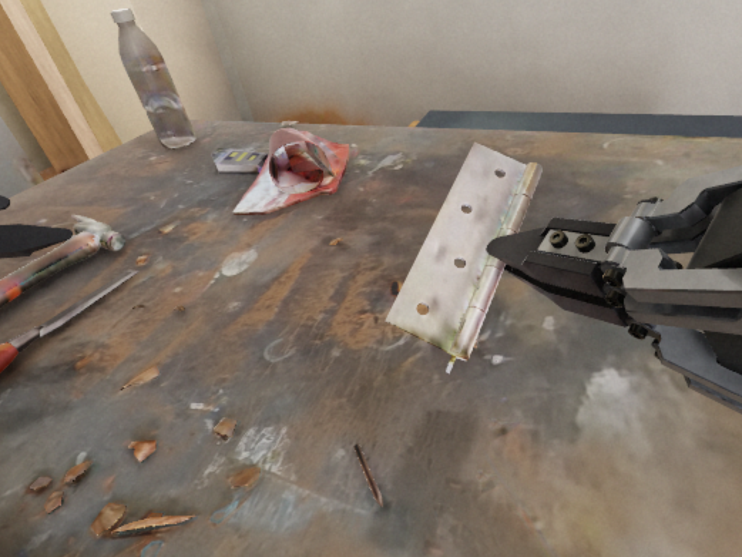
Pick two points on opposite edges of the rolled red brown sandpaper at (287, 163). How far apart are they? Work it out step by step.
Physical span ~ 8.0 cm
Edges: (269, 173), (320, 147)
Apparent span = sqrt((320 - 269)**2 + (173 - 147)**2) = 57 px
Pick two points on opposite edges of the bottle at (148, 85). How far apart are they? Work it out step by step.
Physical span ~ 6.4 cm
Edges: (135, 92), (170, 75)
Apparent span = sqrt((170 - 135)**2 + (92 - 75)**2) = 39 px
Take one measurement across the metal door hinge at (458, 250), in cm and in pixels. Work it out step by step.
Physical span ~ 3.5 cm
Edges: (427, 235), (502, 273)
Apparent span = sqrt((502 - 427)**2 + (273 - 235)**2) = 84 px
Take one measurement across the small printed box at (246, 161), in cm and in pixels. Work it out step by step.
Physical span ~ 7.9 cm
Edges: (215, 161), (264, 161)
Apparent span = 264 - 215 = 49 px
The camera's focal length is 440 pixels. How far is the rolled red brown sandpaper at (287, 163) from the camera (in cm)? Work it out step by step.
Depth = focal length * physical span / apparent span = 440 * 8.0 / 57 = 61.8 cm
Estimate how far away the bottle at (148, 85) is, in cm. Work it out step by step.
Depth = focal length * physical span / apparent span = 440 * 6.4 / 39 = 72.2 cm
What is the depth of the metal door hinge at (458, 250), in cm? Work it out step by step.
Depth = focal length * physical span / apparent span = 440 * 3.5 / 84 = 18.3 cm
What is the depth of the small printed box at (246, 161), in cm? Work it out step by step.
Depth = focal length * physical span / apparent span = 440 * 7.9 / 49 = 70.9 cm
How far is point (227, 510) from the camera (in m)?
0.28
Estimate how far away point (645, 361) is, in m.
0.33
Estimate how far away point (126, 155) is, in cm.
82.0
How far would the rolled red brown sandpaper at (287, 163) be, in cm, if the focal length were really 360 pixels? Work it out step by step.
Depth = focal length * physical span / apparent span = 360 * 8.0 / 57 = 50.5 cm
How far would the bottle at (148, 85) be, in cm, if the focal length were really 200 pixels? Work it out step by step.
Depth = focal length * physical span / apparent span = 200 * 6.4 / 39 = 32.8 cm
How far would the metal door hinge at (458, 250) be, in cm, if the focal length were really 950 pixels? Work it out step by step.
Depth = focal length * physical span / apparent span = 950 * 3.5 / 84 = 39.6 cm
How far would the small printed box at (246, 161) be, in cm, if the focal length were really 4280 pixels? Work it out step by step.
Depth = focal length * physical span / apparent span = 4280 * 7.9 / 49 = 690.0 cm
